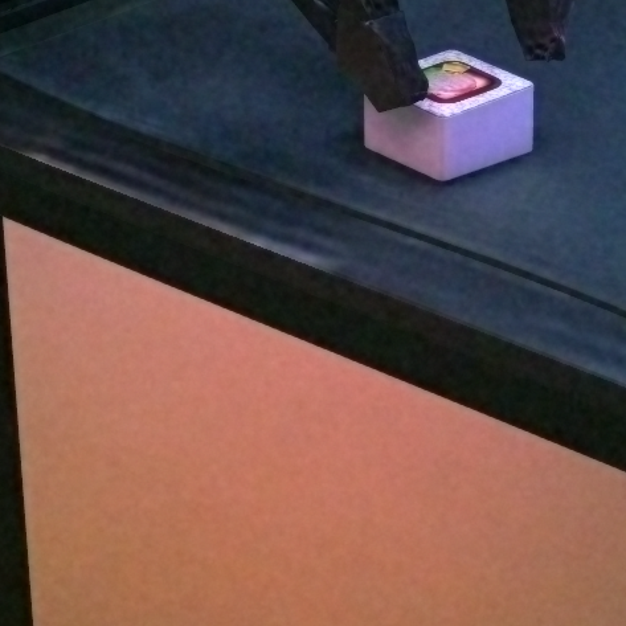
**how much behind the point at (219, 209) is the point at (11, 503)
Use cm. Roughly is fine.**
37 cm.

**Estimate the true distance between the point at (193, 142) and the point at (219, 209). Use cm. Roughly is fine.**
5 cm.

**Estimate the camera's range to the point at (260, 282). Use cm. Roughly is fine.**
78 cm.

**Please report the distance between the lens and the point at (400, 16). Use cm. Roughly is fine.**
78 cm.

